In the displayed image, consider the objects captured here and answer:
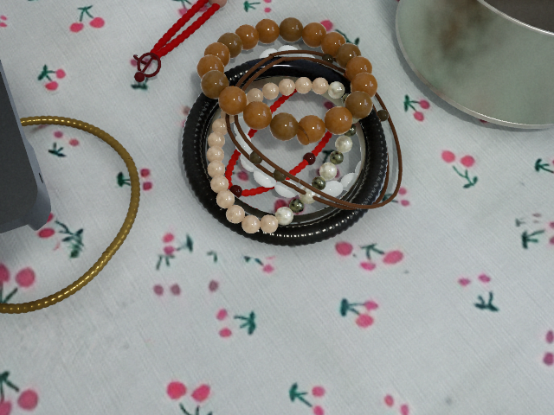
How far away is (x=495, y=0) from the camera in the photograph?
1.009ft

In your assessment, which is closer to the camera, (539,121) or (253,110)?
(253,110)

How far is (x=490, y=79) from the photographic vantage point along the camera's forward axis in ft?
0.839

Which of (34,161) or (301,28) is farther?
(301,28)

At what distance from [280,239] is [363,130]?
0.196ft

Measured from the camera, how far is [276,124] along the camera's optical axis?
244 mm

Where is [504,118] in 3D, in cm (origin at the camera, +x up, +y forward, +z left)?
(3.6, 27.0, -9.2)

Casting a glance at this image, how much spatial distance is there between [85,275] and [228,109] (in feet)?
0.255

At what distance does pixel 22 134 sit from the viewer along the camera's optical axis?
13.8 centimetres

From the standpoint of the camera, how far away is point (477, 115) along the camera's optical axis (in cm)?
27.2

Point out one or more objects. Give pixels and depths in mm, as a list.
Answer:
- red cord bracelet (162, 45): 275 mm
- thin gold bracelet (37, 121): 255 mm
- amber bead bracelet (363, 80): 254 mm
- brown cord jewelry (255, 155): 242 mm

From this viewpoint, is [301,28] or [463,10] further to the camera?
[301,28]

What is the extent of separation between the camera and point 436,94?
10.93 inches

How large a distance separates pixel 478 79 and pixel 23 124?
176 millimetres

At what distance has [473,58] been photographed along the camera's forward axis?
25.3cm

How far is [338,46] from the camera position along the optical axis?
276 millimetres

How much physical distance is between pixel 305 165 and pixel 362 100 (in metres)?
0.035

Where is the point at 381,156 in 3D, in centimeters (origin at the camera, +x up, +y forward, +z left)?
(2.0, 25.8, -4.0)
